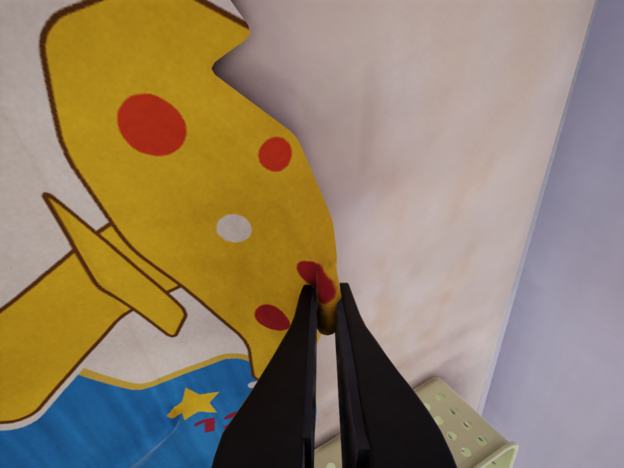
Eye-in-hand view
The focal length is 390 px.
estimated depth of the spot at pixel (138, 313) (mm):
178
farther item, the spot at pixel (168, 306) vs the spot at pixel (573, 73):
spot at pixel (573, 73)
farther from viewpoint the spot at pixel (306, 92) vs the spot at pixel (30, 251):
spot at pixel (306, 92)
